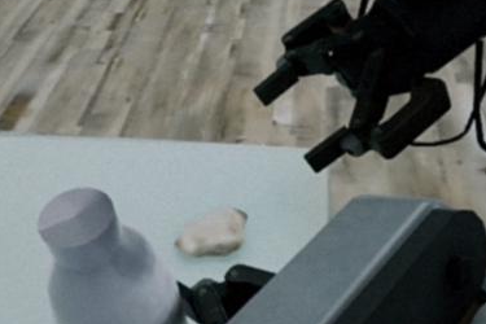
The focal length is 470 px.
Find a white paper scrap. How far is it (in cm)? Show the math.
Pixel: (200, 243)
Endpoints: (180, 234), (242, 231)
Size in the image = √((242 − 180)² + (234 − 231)²) = 62 px
Real size ≈ 5.7 cm
Distance from the camera = focal length × real size / size in the image = 470 × 5.7 / 62 = 43.2 cm
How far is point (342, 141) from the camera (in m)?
0.346
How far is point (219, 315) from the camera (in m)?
0.220
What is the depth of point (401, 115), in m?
0.323
